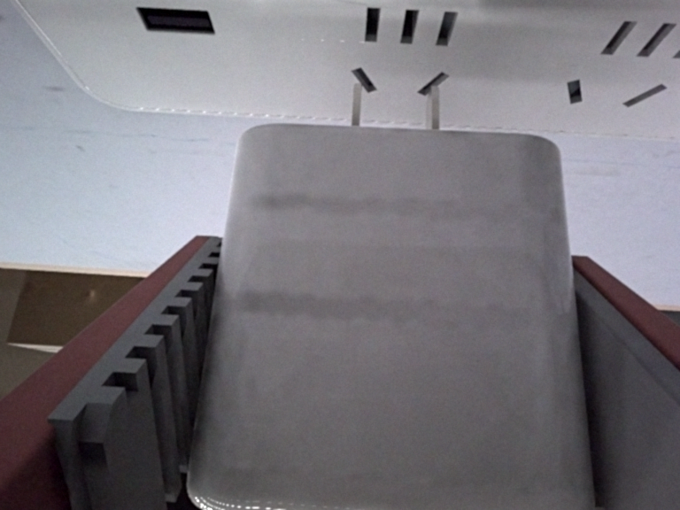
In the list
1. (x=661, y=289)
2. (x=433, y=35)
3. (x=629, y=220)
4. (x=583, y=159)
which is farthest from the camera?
(x=661, y=289)

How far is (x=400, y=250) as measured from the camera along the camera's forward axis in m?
0.06

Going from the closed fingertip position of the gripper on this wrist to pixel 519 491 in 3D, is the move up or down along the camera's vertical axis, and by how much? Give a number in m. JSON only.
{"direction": "down", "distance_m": 0.017}

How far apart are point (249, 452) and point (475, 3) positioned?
0.07m

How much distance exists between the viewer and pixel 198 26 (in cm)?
8.5

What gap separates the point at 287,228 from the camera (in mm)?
58

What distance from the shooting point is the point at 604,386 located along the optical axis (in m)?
0.05

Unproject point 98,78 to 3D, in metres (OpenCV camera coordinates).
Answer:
(-0.051, -0.037, 0.098)

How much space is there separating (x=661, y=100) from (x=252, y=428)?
9.9cm

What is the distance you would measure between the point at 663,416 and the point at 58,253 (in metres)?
0.37

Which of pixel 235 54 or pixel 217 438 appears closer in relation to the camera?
pixel 217 438

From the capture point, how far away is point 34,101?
6.21 inches

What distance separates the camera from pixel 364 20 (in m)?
0.08

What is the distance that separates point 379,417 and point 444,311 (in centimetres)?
1.4

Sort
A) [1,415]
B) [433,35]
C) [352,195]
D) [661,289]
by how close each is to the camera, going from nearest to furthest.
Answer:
[1,415], [352,195], [433,35], [661,289]

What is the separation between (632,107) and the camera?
0.10 m

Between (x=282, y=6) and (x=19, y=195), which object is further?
(x=19, y=195)

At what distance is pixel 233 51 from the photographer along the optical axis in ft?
0.29

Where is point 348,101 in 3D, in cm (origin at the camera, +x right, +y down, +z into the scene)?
(0.2, -3.3, 10.1)

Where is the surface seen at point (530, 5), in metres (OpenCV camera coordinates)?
(0.030, -0.040, 0.075)

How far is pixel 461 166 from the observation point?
0.06m

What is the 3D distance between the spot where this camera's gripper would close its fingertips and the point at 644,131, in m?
0.08

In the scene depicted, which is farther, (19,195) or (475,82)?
(19,195)

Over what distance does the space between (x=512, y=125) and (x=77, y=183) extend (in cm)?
19.7

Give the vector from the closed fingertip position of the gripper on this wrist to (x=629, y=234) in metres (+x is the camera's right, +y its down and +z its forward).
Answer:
(0.138, -0.018, 0.161)

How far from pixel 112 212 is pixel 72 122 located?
0.298 feet

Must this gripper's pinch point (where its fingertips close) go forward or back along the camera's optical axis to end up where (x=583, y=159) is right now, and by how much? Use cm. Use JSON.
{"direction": "forward", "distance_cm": 9.6}
